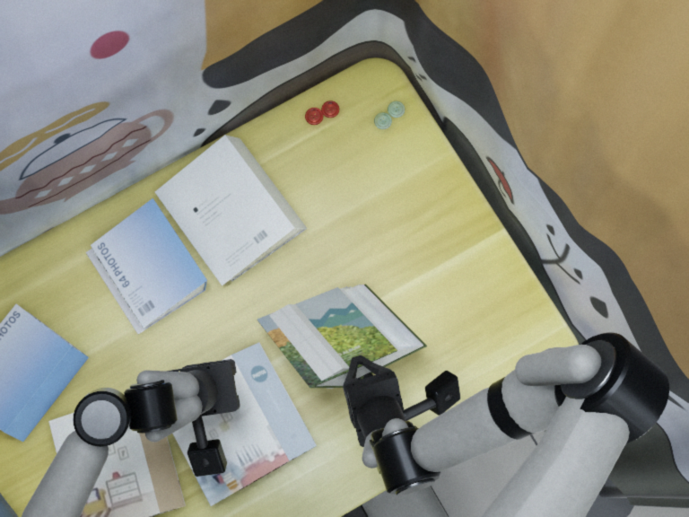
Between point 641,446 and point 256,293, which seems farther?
point 641,446

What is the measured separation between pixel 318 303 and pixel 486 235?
0.29 meters

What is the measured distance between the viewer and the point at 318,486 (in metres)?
1.48

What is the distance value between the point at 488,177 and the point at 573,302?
0.23 meters

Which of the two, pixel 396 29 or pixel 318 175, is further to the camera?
pixel 318 175

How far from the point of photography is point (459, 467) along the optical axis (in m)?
2.21

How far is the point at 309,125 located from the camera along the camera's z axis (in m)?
1.61

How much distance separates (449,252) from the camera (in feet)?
5.11

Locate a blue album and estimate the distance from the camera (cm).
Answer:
(170, 282), 151.5 cm

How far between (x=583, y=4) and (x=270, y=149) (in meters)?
0.78

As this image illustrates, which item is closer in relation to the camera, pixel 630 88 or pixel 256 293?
pixel 630 88

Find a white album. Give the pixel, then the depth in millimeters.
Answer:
(233, 188), 1540 millimeters

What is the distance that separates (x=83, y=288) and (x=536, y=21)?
0.84 m

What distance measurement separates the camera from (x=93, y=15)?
98.8cm

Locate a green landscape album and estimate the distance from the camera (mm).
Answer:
(367, 321), 1434 mm

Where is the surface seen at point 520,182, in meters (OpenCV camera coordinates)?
(0.238, -0.102, 1.369)

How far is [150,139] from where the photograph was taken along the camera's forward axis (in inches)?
55.08

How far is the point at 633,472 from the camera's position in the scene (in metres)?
1.79

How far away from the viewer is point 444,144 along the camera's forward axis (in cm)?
159.6

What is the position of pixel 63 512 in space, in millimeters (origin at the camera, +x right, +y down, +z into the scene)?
(-322, 291, 1161)
